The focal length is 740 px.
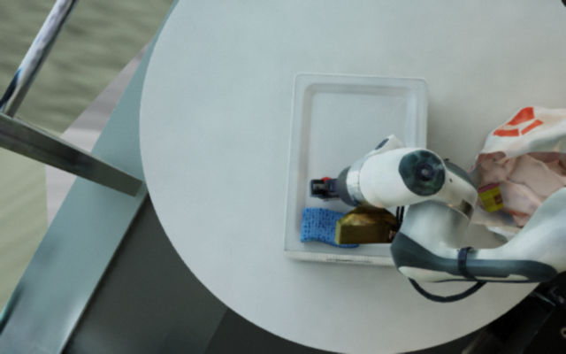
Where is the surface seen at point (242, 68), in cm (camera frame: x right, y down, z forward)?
(-9.0, -24.1, 163.7)

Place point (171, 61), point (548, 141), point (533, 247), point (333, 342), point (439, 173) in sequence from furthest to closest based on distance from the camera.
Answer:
point (171, 61), point (333, 342), point (548, 141), point (439, 173), point (533, 247)

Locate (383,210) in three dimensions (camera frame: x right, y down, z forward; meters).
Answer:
(0.170, 0.056, 1.243)

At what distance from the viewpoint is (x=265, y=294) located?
157.1 cm

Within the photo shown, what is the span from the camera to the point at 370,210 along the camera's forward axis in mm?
1234

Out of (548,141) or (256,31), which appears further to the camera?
(256,31)

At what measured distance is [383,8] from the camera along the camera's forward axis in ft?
5.36

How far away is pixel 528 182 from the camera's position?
1.48m

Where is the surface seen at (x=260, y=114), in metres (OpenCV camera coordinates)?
(-0.050, -0.138, 1.621)

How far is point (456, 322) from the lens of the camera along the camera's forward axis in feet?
5.04

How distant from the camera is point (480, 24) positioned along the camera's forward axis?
161.4 centimetres

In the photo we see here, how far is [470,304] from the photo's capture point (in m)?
1.54

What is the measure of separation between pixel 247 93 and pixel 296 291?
44.7 cm

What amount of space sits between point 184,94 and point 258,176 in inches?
9.85

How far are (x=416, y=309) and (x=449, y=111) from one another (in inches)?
16.98

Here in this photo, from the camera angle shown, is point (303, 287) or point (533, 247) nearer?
point (533, 247)

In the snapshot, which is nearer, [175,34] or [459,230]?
[459,230]

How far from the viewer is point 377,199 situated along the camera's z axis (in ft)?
3.79

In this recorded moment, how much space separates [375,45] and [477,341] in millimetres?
1071

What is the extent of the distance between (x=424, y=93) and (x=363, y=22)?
28.0cm

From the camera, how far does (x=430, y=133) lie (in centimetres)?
159.1

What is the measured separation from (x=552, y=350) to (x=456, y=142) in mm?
473

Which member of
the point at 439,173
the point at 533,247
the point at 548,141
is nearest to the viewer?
the point at 533,247
